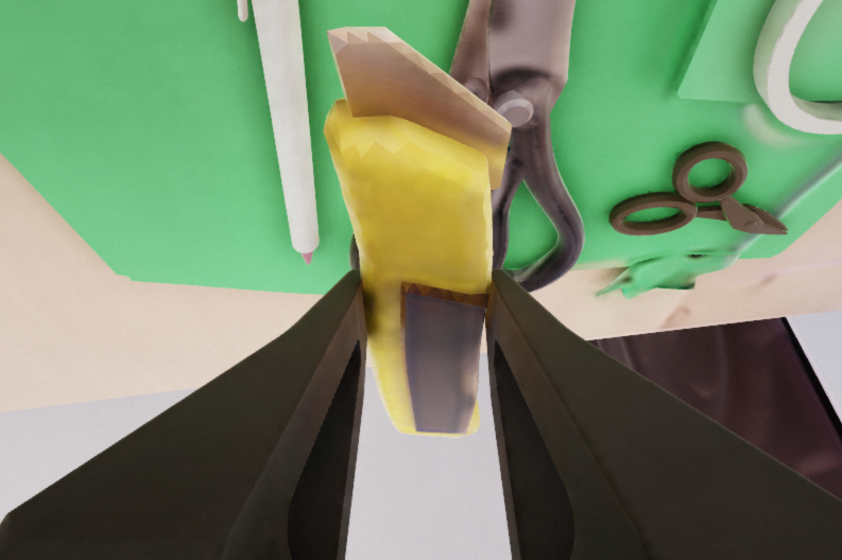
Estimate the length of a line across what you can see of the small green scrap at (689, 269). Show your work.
True size ≈ 5.5 cm
Edge pixels: (611, 282), (733, 263)
Size in the image = √((733 - 611)² + (282 - 263)²) = 123 px
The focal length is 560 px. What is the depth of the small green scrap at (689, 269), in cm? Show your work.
Distance = focal length × true size / size in the image = 560 × 5.5 / 123 = 25.0 cm
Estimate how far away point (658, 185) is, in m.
0.199
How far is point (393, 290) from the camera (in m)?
0.099
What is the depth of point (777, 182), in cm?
20.6
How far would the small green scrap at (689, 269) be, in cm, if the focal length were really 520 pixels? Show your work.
Distance = focal length × true size / size in the image = 520 × 5.5 / 123 = 23.3 cm
